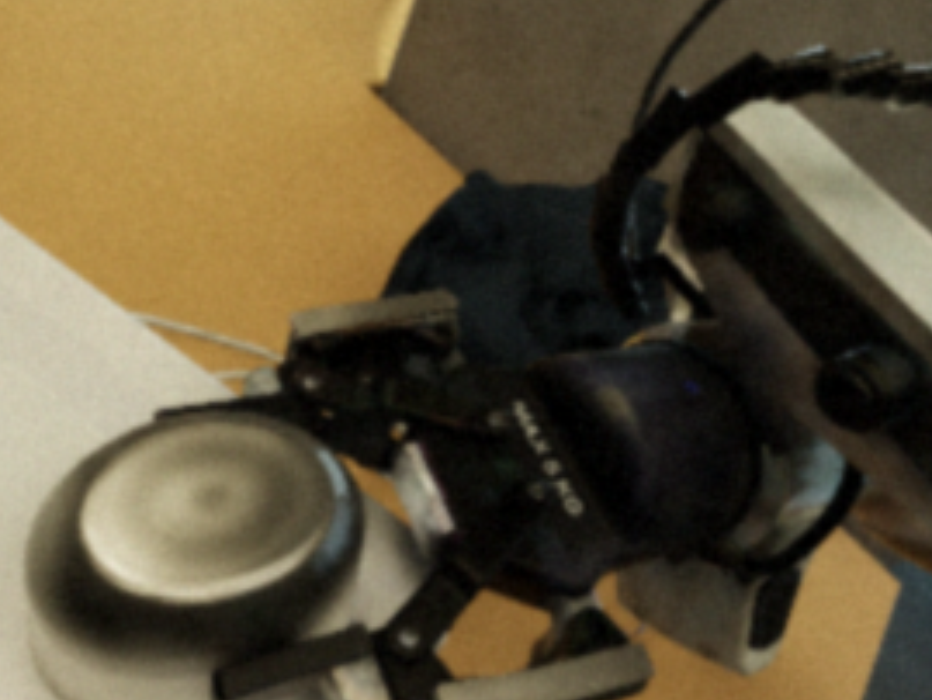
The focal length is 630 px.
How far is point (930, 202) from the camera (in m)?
0.467
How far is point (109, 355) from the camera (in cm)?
21.5
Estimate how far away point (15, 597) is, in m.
0.170
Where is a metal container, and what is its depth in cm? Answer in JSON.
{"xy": [143, 646], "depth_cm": 12.6}
